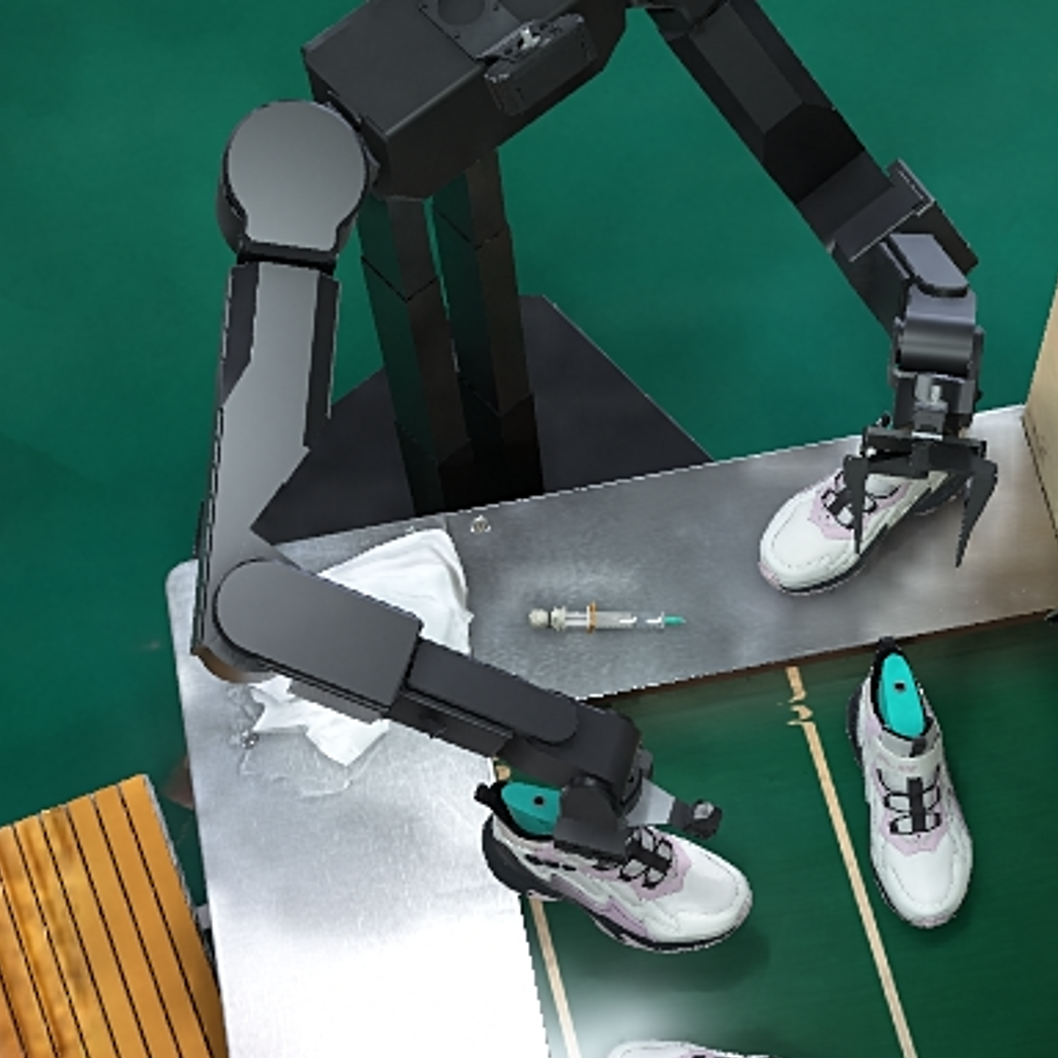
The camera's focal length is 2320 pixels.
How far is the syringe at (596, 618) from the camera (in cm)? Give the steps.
Physical span ≈ 13.4 cm
Opposite edges: (531, 623), (663, 613)
Apparent span = sqrt((663 - 531)^2 + (623 - 613)^2) = 132 px
Distance = focal length * physical span / apparent span = 2320 * 13.4 / 132 = 235.5 cm
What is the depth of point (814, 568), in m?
2.32
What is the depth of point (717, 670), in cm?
234.3
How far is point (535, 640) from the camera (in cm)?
236.7
